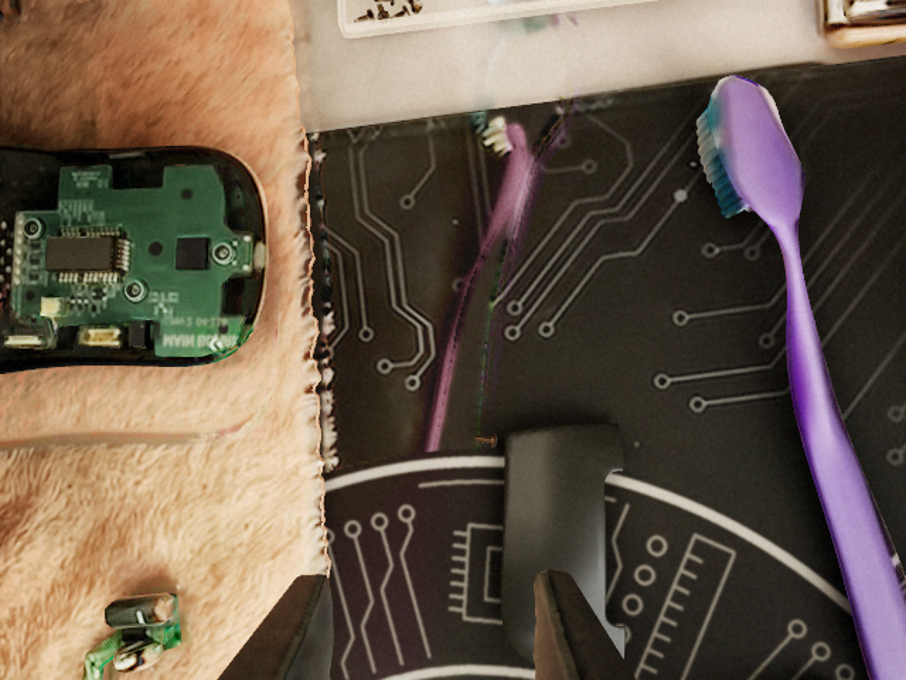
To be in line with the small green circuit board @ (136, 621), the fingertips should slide 6.9 centimetres left.
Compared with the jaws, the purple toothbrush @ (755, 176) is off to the right.
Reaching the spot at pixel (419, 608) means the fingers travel 0.5 centimetres left, 4.4 centimetres down and 3.0 centimetres forward.
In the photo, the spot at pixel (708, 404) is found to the right of the gripper.
